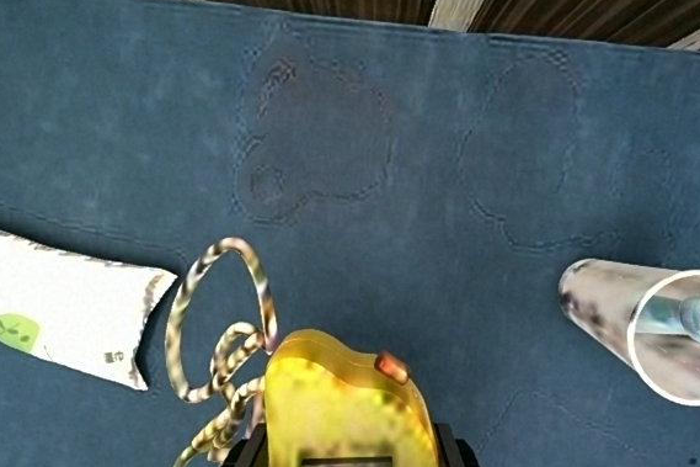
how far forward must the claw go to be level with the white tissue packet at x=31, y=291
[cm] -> 9.3cm.
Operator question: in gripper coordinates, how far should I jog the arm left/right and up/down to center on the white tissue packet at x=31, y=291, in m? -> 0.251m left / 0.036m up.
